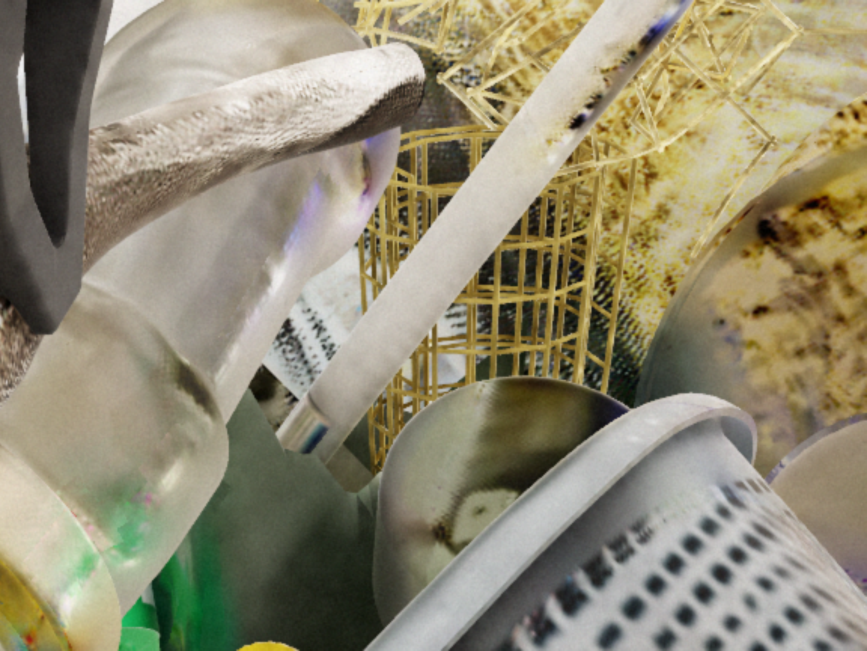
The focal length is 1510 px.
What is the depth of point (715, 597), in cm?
27.1
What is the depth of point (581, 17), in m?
0.471
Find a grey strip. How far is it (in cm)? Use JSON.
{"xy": [488, 214], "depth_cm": 39.4}
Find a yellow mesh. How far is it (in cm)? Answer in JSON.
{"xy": [702, 73], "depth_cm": 38.9}
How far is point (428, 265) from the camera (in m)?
0.404
